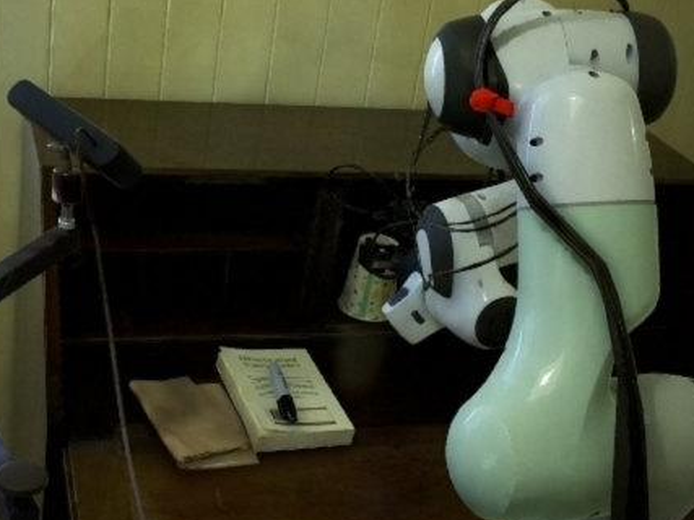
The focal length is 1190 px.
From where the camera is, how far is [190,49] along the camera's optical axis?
1779 millimetres

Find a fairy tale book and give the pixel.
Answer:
(296, 364)

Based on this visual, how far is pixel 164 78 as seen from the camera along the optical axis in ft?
5.862

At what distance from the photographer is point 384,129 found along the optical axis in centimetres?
180.4

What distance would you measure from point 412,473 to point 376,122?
0.593 meters

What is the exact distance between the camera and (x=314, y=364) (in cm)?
160.7

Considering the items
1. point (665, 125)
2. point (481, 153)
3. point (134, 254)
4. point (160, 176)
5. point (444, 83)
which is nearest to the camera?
point (444, 83)

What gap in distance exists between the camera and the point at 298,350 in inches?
64.40

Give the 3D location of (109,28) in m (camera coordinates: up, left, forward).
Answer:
(0.340, 0.348, 1.727)

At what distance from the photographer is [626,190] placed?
92.0cm

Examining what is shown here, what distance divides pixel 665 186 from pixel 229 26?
0.693 meters

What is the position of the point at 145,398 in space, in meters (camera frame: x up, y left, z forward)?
(-0.174, 0.252, 1.474)

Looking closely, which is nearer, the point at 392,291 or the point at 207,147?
the point at 207,147

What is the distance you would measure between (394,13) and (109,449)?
83.8 cm

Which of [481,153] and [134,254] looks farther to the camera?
[134,254]

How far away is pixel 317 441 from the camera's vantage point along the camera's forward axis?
4.812ft

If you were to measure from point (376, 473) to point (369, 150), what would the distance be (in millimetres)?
490

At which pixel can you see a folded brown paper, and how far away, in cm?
(200, 426), 145.2 cm

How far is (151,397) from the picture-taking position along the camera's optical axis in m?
1.482
